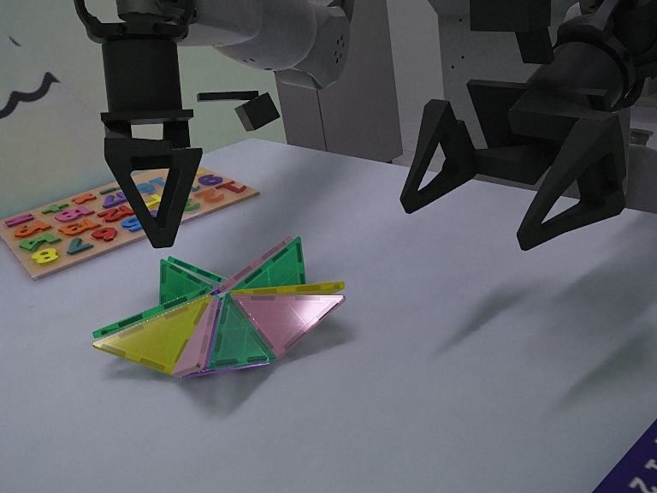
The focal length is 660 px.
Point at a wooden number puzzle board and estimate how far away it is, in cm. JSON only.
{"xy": [107, 224], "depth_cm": 83.0}
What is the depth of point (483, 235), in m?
0.654
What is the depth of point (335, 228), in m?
0.726
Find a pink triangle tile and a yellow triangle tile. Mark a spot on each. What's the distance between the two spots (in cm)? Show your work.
Pink triangle tile: at (291, 320), depth ≈ 51.3 cm
Yellow triangle tile: at (152, 339), depth ≈ 52.0 cm
Difference in the image plane ≈ 11.1 cm
Depth difference = 52.0 − 51.3 = 0.7 cm
Distance = √(difference in the image plane² + depth difference²) = √(11.1² + 0.7²) = 11.1 cm
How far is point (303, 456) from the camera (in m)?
0.415
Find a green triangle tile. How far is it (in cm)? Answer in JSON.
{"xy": [197, 270], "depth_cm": 58.7}
